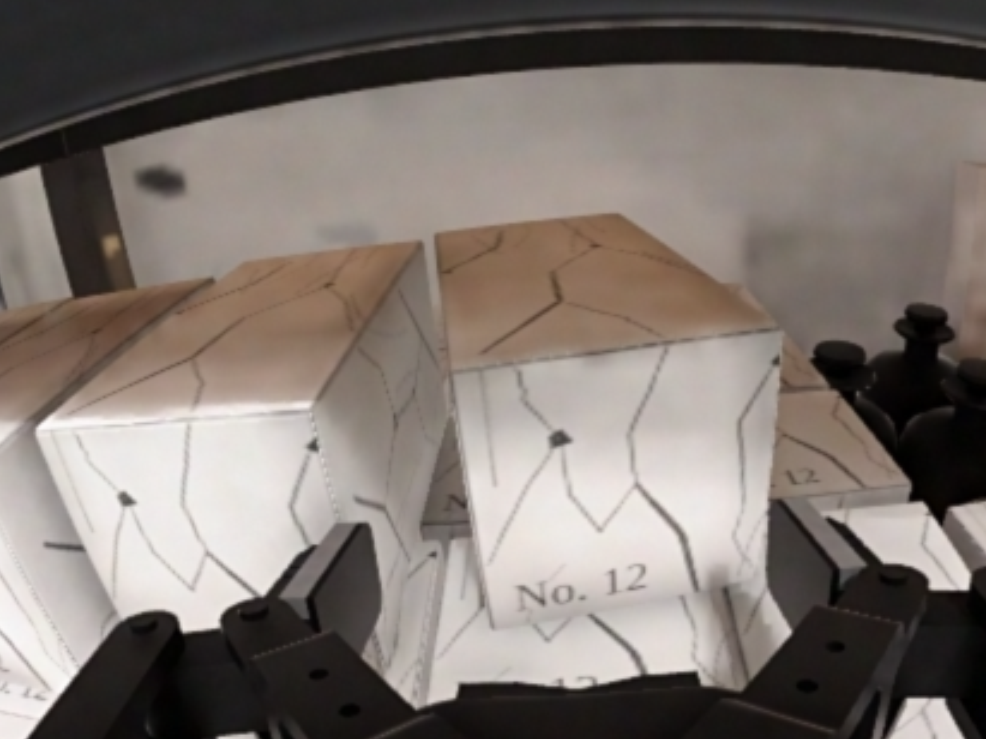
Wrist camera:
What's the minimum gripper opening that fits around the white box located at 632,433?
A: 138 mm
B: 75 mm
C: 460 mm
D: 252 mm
B

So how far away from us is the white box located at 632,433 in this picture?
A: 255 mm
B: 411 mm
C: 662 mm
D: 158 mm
D

